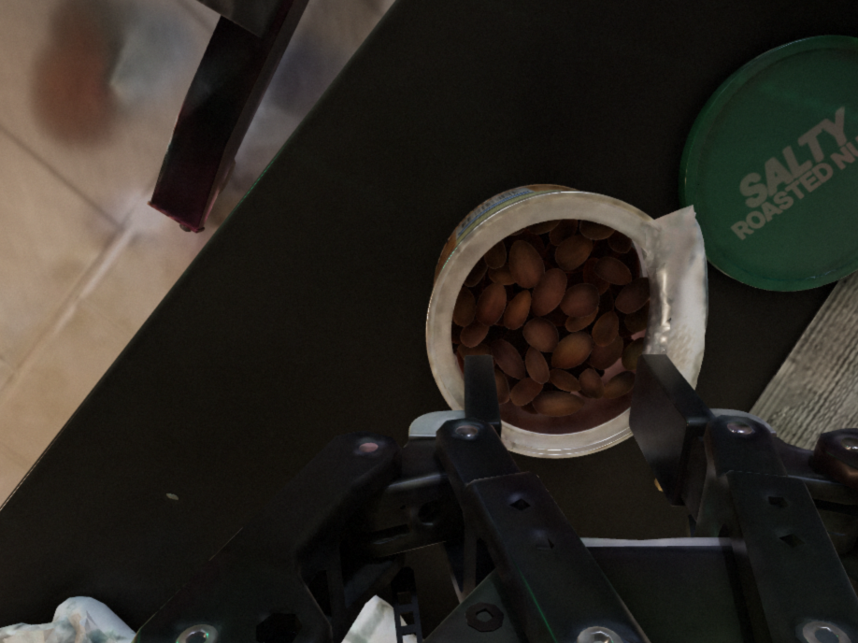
The almond at <553, 278> — depth? Measure in centimetres. Return JSON. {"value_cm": 21.8}
Out of the open can at <676, 311> and the surface at <835, 165>, which is closer to the end effector? Return JSON. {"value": "open can at <676, 311>"}
Closer to the jaws, the surface at <819, 40> or is it the green lid at <797, 212>? Return JSON. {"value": "green lid at <797, 212>"}
Check whether the surface at <117, 530> sits less than 11 cm away from the jaw tips. Return JSON. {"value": false}
Is my end effector aligned on the almond at <553, 278> inside 3 cm? Return JSON. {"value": true}
